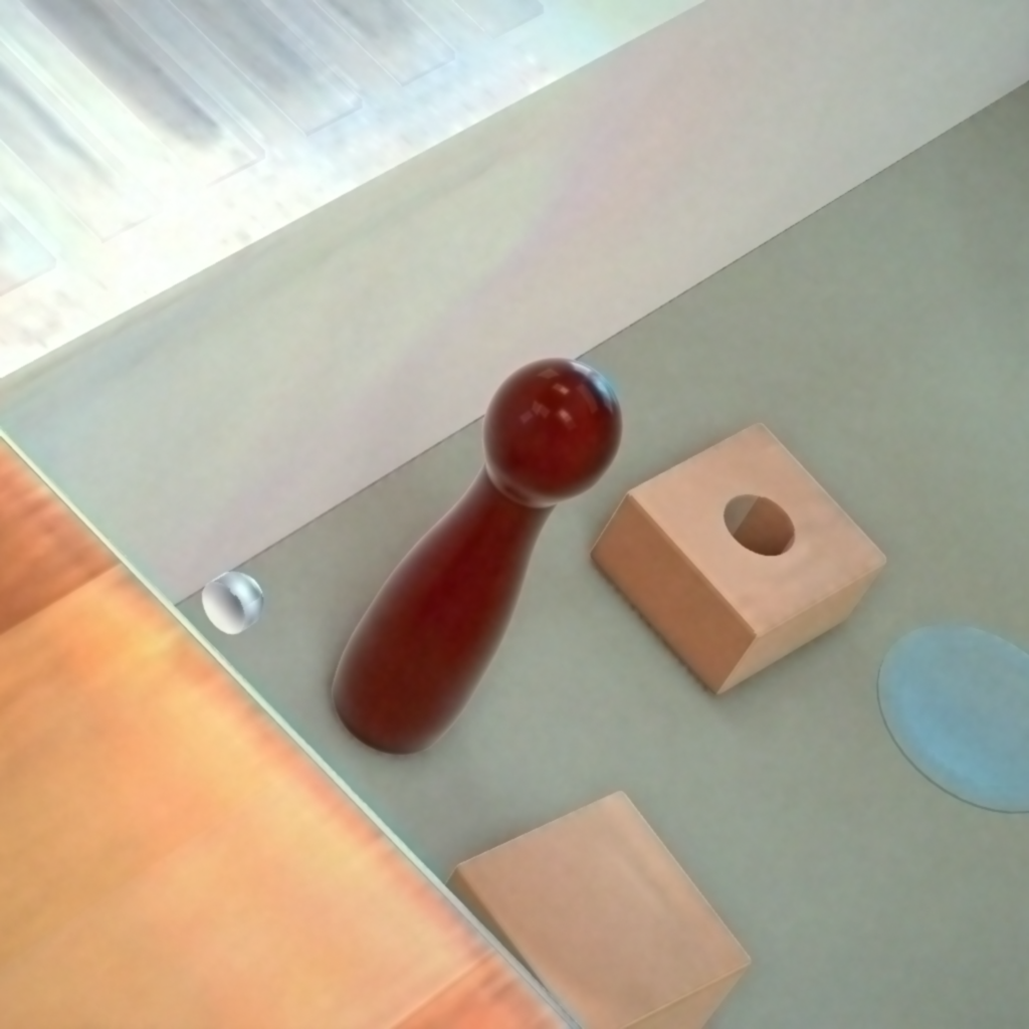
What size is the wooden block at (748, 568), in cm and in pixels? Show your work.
True size ≈ 3.4 cm
Opposite edges: (662, 473), (812, 639)
Size in the image = √((812 − 662)² + (639 − 473)²) = 224 px
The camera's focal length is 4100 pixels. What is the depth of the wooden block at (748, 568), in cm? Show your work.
Distance from the camera = focal length × true size / size in the image = 4100 × 3.4 / 224 = 62.2 cm
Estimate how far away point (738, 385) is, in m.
0.640
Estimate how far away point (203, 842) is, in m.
0.430
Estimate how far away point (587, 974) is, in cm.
51.9
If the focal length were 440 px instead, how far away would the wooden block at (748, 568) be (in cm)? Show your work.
Distance from the camera = focal length × true size / size in the image = 440 × 3.4 / 224 = 6.7 cm
